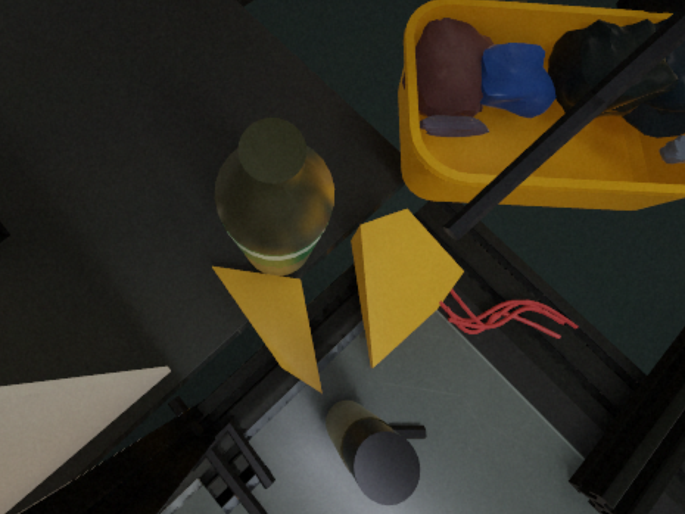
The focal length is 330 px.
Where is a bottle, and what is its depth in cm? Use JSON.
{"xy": [295, 201], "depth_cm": 13.7}
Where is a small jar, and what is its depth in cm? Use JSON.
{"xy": [346, 423], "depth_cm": 19.9}
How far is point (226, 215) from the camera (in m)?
0.154
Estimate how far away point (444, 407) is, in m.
0.264
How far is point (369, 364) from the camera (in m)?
0.269
